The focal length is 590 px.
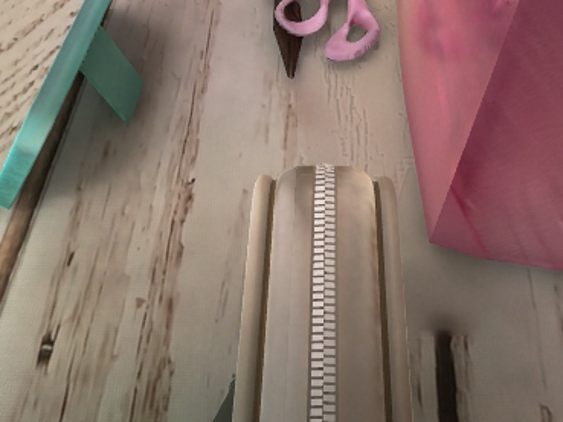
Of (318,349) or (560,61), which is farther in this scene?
(560,61)

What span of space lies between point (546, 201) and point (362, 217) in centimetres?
16.1

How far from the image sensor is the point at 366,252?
0.096 metres

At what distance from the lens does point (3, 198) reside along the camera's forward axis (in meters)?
0.273

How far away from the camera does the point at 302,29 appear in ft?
1.114

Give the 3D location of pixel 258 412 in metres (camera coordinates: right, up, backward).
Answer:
(-0.003, -0.029, -0.084)

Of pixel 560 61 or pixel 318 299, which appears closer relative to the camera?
pixel 318 299

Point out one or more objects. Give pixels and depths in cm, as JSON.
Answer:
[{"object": "needle nose pliers", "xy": [289, 55], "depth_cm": 33.7}, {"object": "phone", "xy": [83, 40], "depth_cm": 25.9}, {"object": "pink scissors", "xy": [347, 49], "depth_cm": 33.6}, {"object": "beige zip wallet", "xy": [293, 375], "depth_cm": 8.4}]

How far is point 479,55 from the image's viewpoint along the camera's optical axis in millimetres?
195

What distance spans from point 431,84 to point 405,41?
71 millimetres

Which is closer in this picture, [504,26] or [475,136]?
[504,26]

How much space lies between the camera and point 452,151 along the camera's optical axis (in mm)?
231

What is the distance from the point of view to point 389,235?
9.9 cm

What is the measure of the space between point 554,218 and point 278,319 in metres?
0.188

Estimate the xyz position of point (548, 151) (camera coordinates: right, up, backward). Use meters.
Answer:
(0.097, 0.022, -0.210)

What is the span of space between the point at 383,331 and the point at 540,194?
0.165 metres

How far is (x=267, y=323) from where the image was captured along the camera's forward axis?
0.299 feet

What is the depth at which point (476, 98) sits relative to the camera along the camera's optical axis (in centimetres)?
19.9
